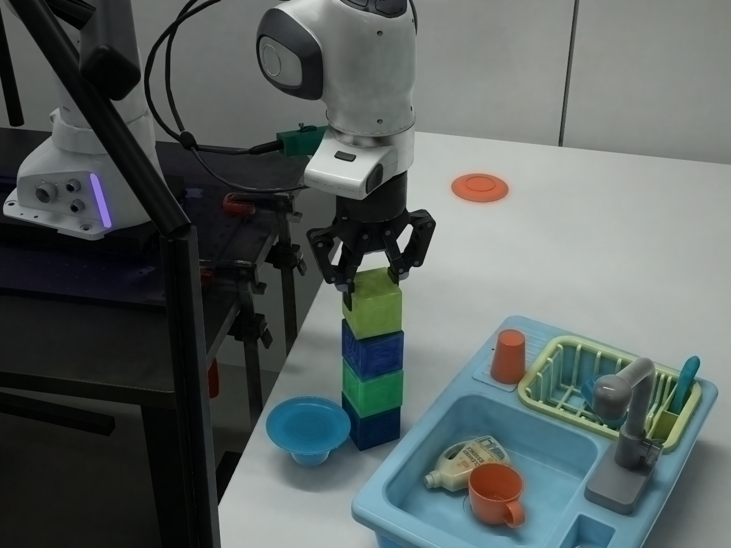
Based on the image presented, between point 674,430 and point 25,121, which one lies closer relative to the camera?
point 674,430

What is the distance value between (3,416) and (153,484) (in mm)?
760

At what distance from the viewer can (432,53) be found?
6.016 feet

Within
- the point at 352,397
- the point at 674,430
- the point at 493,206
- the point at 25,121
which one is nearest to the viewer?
the point at 674,430

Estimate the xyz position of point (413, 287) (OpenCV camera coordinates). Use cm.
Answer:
(7.0, 2.1, 149.2)

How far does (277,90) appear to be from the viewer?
194.7cm

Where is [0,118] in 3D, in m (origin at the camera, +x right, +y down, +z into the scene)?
(-0.769, -0.328, 2.132)

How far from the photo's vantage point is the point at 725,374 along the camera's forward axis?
133.1 cm

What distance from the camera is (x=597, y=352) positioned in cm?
120.4

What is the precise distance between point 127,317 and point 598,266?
2.347ft

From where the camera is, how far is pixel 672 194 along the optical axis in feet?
5.664

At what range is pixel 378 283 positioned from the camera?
1119mm

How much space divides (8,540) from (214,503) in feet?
4.131

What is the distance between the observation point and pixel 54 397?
2275 millimetres

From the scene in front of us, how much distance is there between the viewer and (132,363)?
1.167m

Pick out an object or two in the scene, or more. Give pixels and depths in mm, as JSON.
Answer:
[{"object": "dark blue block", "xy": [364, 435], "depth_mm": 1196}, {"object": "orange plate", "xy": [497, 190], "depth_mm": 1719}, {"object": "light yellow green drying rack", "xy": [566, 417], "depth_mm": 1104}, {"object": "light green block", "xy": [385, 307], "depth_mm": 1108}, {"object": "blue container", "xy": [329, 427], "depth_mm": 1179}, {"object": "orange container", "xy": [489, 488], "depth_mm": 1095}]

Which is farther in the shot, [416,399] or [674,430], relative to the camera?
[416,399]

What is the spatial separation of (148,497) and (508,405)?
111.4cm
